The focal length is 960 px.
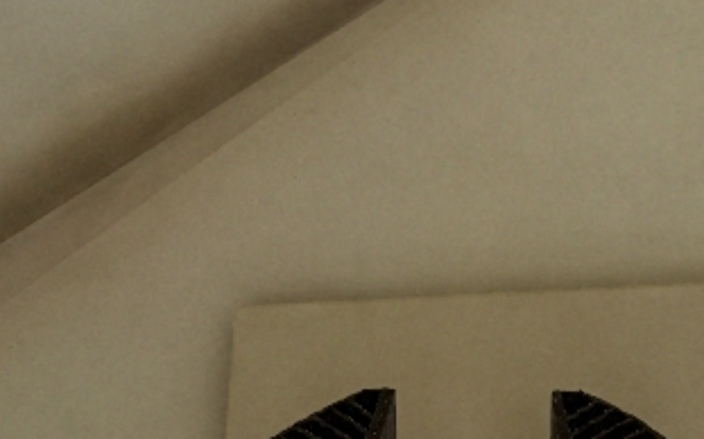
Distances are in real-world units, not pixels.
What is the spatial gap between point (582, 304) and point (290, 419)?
0.274 feet

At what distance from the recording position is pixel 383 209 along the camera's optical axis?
302 millimetres

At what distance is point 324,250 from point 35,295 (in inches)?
3.43

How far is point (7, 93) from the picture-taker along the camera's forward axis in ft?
0.871

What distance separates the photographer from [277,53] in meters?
0.319

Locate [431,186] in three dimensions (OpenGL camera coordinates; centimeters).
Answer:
(2.5, 1.1, -30.2)

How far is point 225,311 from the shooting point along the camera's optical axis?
0.981 feet

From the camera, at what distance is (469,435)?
0.254m

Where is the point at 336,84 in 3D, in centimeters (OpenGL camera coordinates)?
(-0.5, 4.5, -32.0)

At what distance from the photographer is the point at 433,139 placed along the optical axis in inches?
12.12

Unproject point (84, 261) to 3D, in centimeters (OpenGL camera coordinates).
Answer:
(-8.0, -1.2, -31.2)

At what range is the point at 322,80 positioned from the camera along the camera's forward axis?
32.2 centimetres

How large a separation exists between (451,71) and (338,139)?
0.144ft

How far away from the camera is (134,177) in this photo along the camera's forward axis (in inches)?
12.58

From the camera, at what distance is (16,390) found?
301 mm
